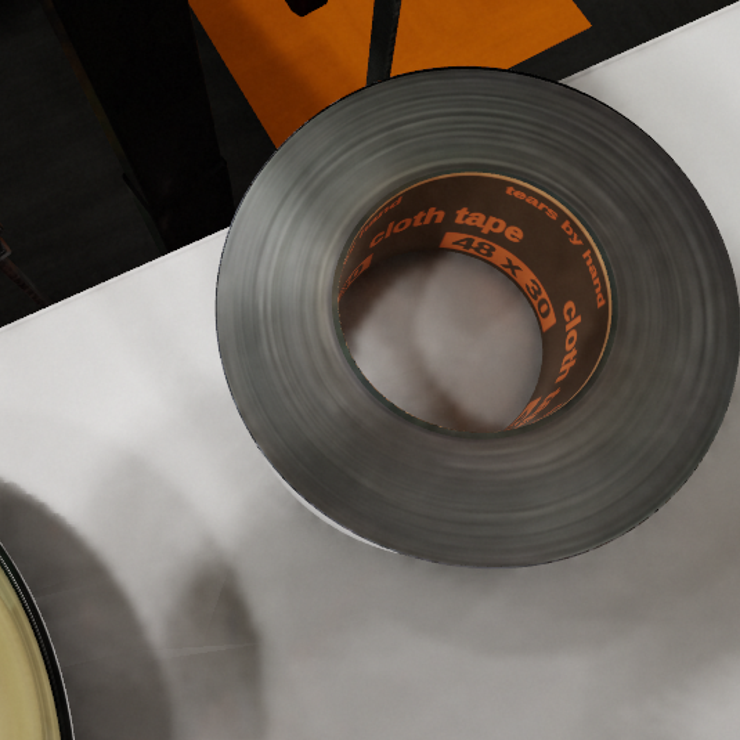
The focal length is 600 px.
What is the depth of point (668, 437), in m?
0.157
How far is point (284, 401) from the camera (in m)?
0.161
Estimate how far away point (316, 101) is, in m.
1.052
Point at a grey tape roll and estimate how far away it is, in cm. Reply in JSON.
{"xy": [642, 401], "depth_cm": 15.9}
